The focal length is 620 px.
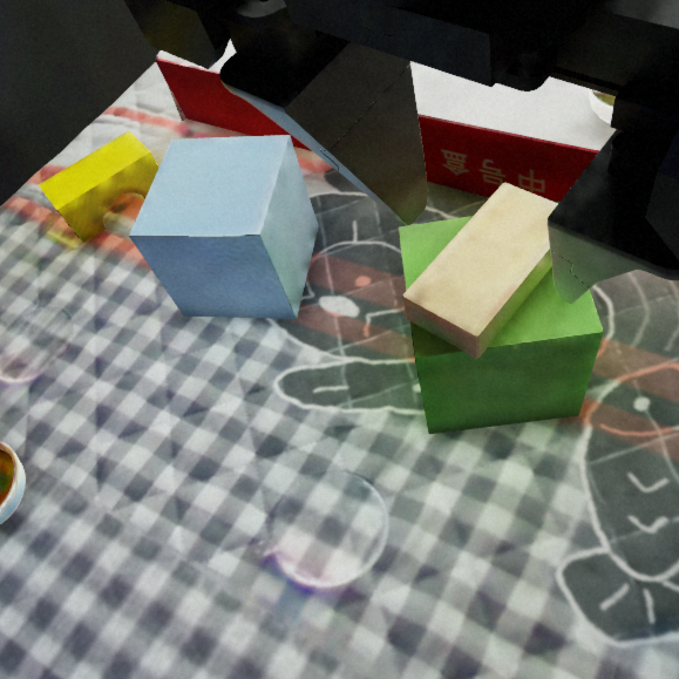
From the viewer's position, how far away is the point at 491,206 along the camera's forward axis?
216mm

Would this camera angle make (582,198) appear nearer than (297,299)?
Yes

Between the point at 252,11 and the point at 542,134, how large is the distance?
0.23 meters

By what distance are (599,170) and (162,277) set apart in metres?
0.21

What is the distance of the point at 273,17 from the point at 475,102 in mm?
237

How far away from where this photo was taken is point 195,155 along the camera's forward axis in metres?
0.28

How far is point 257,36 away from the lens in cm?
15.6

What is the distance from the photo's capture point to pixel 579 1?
0.11 metres

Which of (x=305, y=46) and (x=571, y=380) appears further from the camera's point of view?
(x=571, y=380)

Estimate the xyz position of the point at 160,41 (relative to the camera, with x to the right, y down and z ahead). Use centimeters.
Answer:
(-4.9, -8.1, 17.1)

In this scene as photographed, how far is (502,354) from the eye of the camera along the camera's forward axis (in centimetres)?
20.3

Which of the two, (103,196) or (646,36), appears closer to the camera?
(646,36)

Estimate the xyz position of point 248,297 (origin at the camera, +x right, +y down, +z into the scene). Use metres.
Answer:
(-0.042, -0.020, 0.288)

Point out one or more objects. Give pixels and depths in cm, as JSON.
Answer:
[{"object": "green cube", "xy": [550, 374], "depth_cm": 21.5}, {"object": "beige block", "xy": [475, 271], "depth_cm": 20.2}, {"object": "blue cube", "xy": [233, 208], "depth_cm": 26.1}, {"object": "yellow block", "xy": [92, 178], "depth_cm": 34.3}]

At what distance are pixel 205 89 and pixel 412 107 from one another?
220 mm

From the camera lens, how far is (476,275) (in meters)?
0.20

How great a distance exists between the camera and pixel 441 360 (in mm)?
205

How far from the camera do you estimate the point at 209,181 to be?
0.27 m
